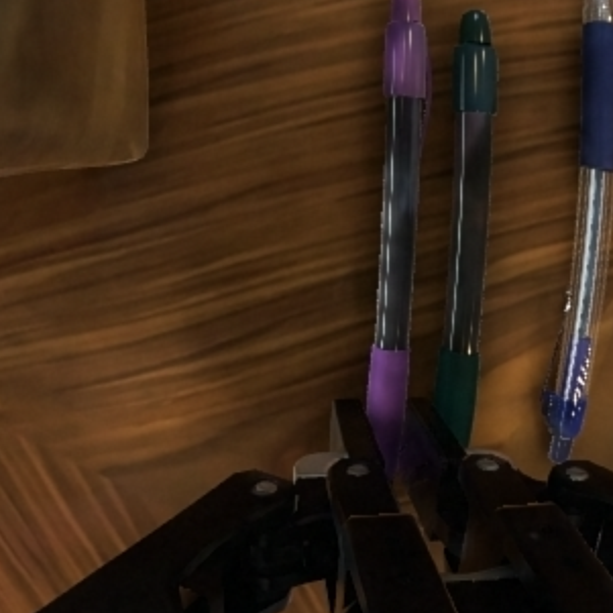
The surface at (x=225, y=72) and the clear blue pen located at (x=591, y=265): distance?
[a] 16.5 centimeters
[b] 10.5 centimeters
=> [b] 10.5 centimeters
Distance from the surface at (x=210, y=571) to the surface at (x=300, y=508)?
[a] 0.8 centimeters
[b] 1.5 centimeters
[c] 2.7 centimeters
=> [c] 2.7 centimeters
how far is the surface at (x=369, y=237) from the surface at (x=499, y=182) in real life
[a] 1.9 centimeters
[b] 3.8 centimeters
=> [b] 3.8 centimeters
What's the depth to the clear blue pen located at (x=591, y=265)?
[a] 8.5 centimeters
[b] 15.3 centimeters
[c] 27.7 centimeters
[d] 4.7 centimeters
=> [b] 15.3 centimeters
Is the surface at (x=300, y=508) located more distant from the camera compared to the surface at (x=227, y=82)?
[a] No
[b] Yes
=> [a] No
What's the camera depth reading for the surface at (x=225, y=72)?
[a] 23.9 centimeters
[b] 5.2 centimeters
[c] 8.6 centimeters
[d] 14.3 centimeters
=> [d] 14.3 centimeters
